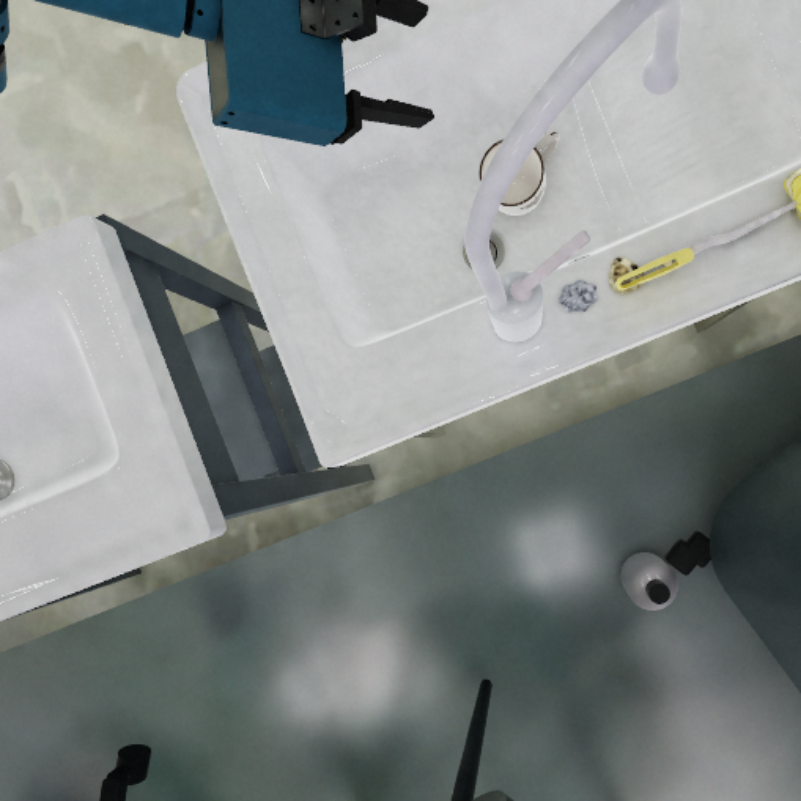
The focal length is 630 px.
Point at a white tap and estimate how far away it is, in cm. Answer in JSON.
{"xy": [515, 328], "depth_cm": 60.4}
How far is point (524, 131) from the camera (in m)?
0.346
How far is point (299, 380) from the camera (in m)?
0.698
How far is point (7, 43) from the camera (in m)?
1.558
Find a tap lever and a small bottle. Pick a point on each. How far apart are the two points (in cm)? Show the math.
Tap lever: pixel (524, 288), depth ≈ 56.0 cm
Small bottle: pixel (636, 583), depth ≈ 105.1 cm
Difference in the image plane ≈ 42.6 cm
Depth difference = 105.1 - 56.0 = 49.1 cm
Straight-line distance = sqrt(difference in the image plane^2 + depth difference^2) = sqrt(42.6^2 + 49.1^2) = 65.0 cm
